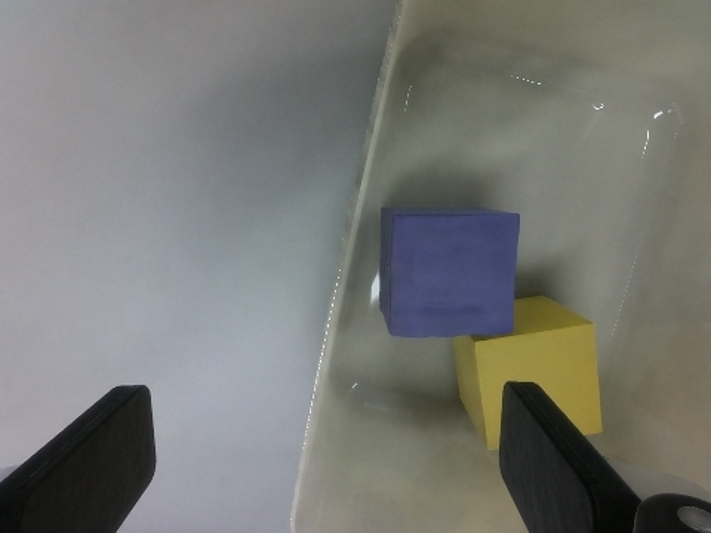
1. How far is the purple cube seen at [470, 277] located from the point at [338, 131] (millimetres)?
Approx. 118 millimetres.
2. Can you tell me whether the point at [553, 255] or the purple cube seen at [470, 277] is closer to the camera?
The purple cube seen at [470, 277].
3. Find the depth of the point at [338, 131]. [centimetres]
Approx. 26.7 centimetres.
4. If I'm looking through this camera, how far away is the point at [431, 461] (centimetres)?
Approx. 24.7 centimetres.
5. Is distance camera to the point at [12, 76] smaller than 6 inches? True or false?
False.
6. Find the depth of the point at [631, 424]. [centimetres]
Approx. 25.7 centimetres.
